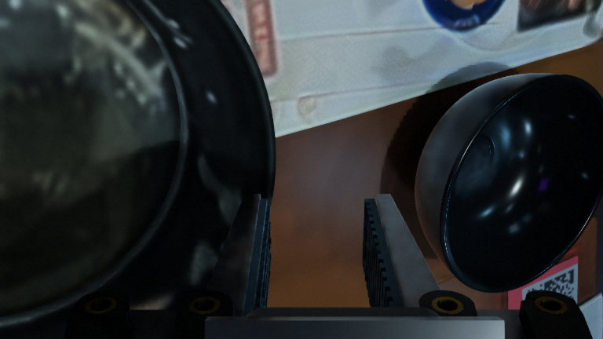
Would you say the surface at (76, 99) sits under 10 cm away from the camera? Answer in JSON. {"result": false}
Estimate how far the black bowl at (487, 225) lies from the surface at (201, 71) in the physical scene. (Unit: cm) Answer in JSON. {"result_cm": 20.4}
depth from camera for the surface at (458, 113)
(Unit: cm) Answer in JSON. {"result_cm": 30.0}
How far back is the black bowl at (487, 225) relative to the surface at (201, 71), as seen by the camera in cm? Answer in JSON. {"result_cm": 13.0}
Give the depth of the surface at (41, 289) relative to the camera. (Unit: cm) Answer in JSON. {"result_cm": 25.9}
